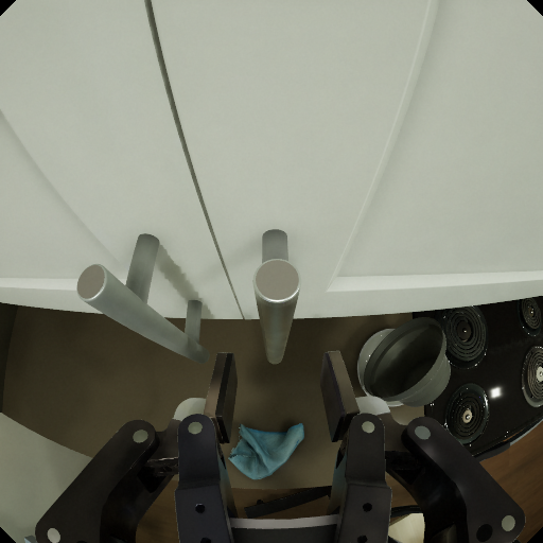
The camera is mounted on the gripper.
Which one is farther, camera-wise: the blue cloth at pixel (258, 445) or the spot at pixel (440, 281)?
The blue cloth at pixel (258, 445)
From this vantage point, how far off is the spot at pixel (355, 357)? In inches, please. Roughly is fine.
Around 24 in
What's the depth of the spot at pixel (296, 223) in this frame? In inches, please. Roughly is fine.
Around 4 in
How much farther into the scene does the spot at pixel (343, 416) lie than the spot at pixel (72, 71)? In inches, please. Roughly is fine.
Around 2 in
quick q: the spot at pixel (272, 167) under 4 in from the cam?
Yes
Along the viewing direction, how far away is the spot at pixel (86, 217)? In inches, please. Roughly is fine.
Around 3 in
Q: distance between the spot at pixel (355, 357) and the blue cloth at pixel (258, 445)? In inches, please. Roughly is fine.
Around 13 in
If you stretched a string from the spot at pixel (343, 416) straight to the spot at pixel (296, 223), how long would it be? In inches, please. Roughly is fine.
Around 3 in
